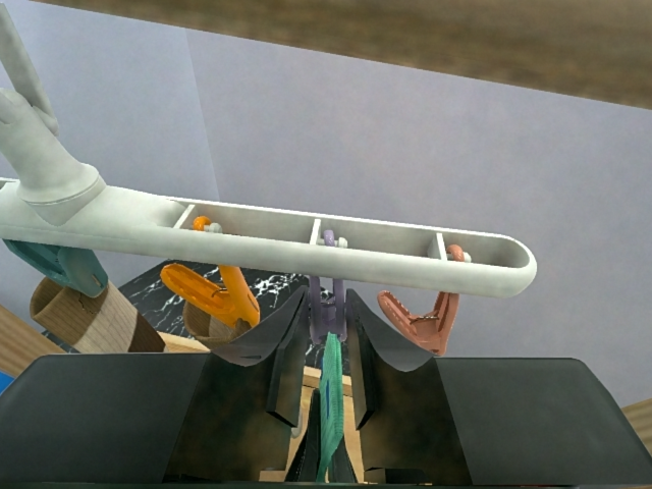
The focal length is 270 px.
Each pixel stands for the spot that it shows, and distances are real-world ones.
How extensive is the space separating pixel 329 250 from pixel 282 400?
50 mm

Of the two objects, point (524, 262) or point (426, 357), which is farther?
point (524, 262)

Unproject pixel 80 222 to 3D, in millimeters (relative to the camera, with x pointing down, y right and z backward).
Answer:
(-8, -91, -105)

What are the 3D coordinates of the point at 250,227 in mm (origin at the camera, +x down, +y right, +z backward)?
(-7, -33, -122)

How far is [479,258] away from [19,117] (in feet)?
0.554

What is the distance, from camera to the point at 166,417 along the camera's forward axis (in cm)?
2.9

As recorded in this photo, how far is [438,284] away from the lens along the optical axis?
0.103 metres

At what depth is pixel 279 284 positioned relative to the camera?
689 mm

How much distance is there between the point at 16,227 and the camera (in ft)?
0.360

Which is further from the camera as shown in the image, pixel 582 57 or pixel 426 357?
pixel 426 357

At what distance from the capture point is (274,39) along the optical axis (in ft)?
0.167

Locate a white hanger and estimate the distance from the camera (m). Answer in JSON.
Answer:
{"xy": [66, 213], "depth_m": 0.103}

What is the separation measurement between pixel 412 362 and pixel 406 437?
0.70 inches

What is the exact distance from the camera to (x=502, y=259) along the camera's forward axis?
114mm

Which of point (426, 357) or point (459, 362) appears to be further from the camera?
point (426, 357)

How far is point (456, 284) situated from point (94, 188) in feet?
0.466

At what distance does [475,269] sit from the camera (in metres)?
0.097

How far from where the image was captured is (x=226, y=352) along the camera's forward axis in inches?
2.67
